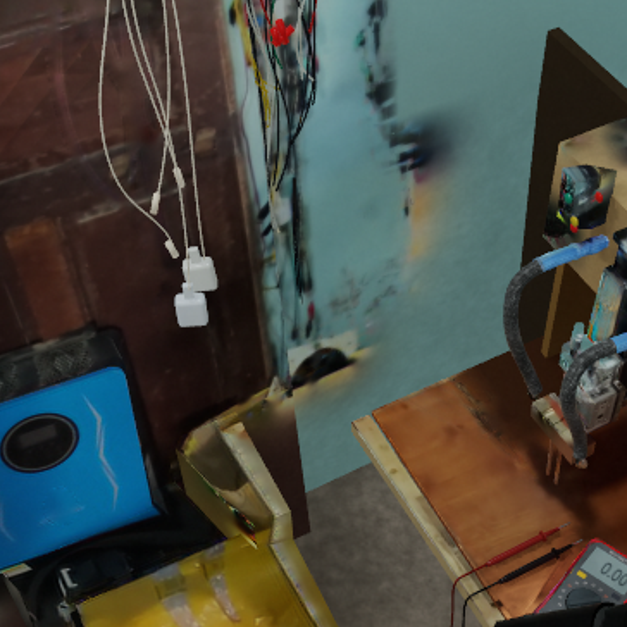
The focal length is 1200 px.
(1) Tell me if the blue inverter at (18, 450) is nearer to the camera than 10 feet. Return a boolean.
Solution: True
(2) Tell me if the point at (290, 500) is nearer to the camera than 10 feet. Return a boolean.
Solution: True
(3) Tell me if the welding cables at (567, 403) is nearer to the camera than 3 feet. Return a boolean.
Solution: False
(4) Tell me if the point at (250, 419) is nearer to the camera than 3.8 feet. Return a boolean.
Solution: False
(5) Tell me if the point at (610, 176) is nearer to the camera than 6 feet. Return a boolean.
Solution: True
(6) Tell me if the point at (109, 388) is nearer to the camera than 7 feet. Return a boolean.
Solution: True
